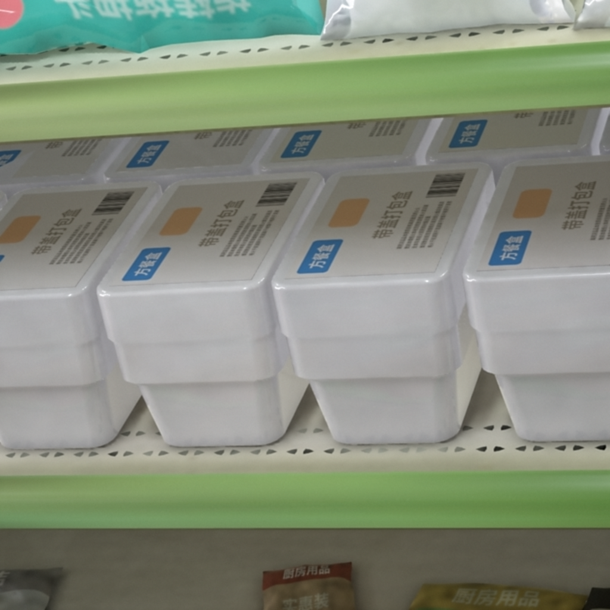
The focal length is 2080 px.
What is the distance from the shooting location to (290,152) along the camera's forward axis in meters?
1.471

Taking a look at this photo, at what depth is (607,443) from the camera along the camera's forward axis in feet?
4.234

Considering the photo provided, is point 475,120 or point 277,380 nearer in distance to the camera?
point 277,380

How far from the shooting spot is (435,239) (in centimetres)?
130.3

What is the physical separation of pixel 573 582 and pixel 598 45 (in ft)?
2.053

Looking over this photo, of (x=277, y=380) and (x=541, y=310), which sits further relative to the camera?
(x=277, y=380)

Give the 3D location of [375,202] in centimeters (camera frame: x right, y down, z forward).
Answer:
(4.6, -6.8, 136.9)

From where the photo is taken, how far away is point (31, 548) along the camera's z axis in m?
1.822

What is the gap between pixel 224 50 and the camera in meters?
1.220

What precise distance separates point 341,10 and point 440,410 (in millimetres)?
271

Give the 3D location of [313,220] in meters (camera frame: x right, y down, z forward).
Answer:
(0.006, -0.056, 1.363)

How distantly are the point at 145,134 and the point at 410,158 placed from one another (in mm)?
271

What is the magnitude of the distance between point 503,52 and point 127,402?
0.418m

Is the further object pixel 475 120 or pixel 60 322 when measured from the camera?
pixel 475 120

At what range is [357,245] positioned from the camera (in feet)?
4.315

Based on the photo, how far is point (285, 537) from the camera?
1.766 metres

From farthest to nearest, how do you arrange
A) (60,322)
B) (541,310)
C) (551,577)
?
(551,577), (60,322), (541,310)

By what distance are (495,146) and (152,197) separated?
0.240 metres

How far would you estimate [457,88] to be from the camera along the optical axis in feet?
3.756

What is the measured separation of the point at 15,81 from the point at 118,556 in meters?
0.649

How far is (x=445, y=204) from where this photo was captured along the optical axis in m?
1.346

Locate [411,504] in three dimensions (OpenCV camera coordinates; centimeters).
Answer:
(6.6, 12.4, 129.6)

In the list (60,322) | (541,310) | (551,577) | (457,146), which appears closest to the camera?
(541,310)
